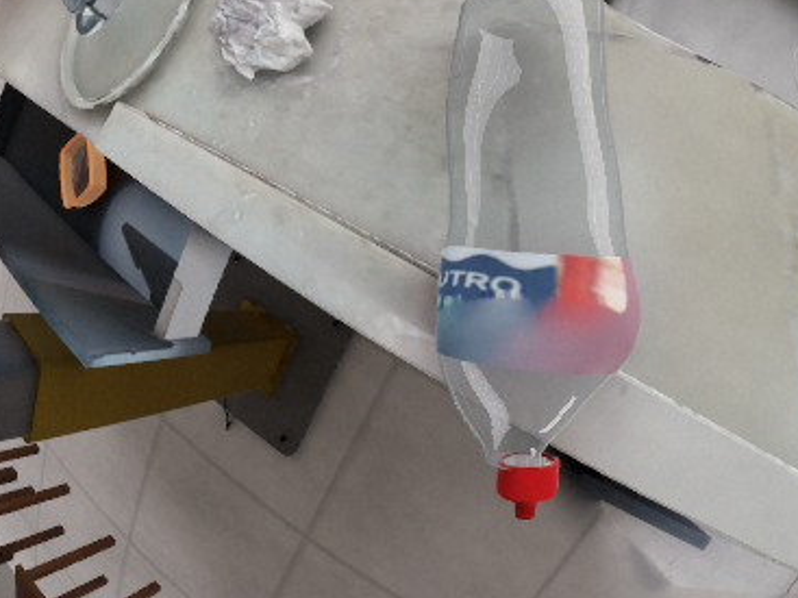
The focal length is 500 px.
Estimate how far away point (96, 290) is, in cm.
50.9
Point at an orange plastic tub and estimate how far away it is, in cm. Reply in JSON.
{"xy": [85, 175], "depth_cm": 60.0}
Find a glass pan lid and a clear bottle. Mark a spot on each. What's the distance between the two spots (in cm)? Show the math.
Glass pan lid: at (116, 14), depth ≈ 27.9 cm
Clear bottle: at (516, 181), depth ≈ 17.9 cm
Gap across the image ≈ 31.3 cm
Depth gap = 27.9 − 17.9 = 10.0 cm
Total distance = √(gap across the image² + depth gap²) = √(31.3² + 10.0²) = 32.9 cm
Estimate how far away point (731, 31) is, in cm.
34.2
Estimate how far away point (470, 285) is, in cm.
18.5
